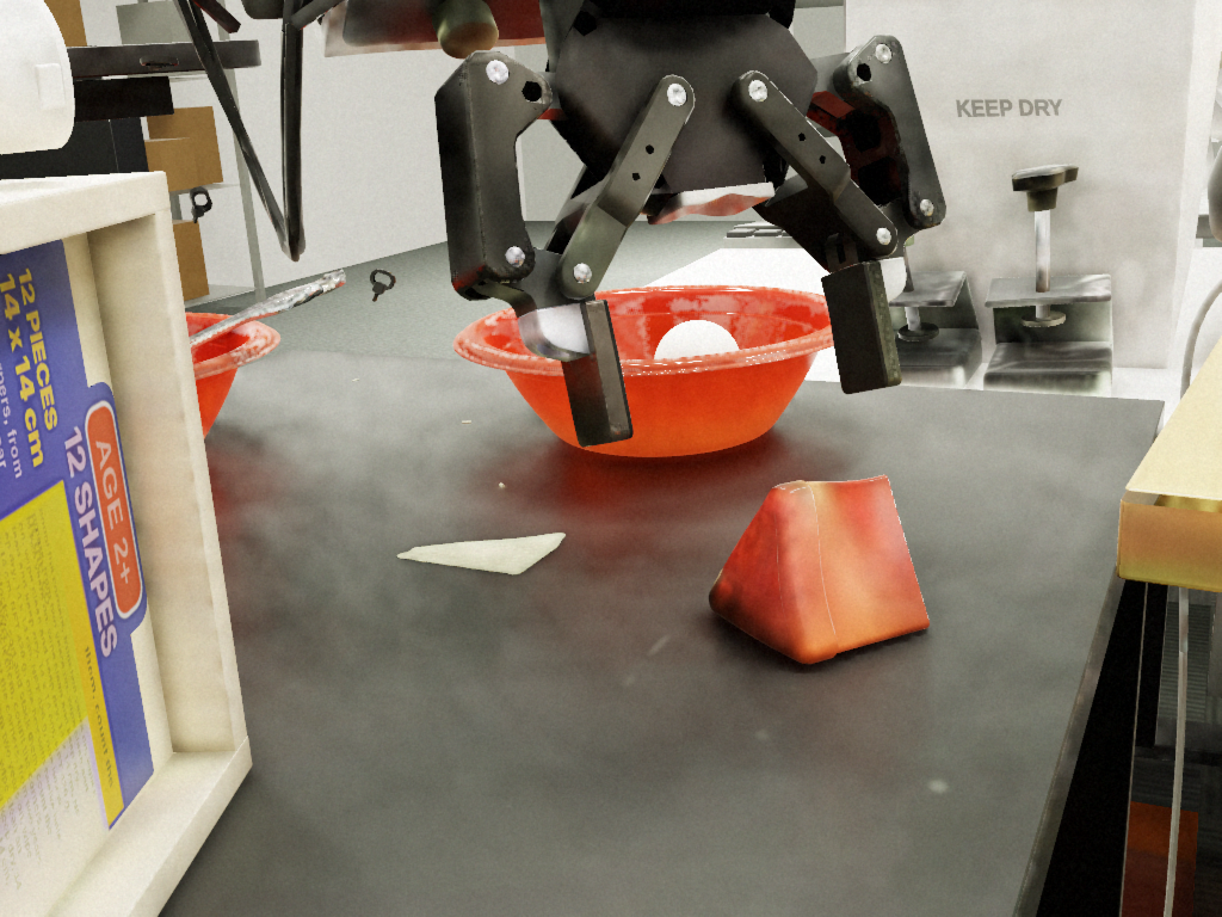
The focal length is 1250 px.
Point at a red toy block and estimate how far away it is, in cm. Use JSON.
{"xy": [820, 585], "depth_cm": 33.5}
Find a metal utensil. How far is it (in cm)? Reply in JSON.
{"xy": [275, 309], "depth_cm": 50.8}
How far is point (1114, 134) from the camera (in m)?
0.92
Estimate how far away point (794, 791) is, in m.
0.28
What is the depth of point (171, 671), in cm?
28.4
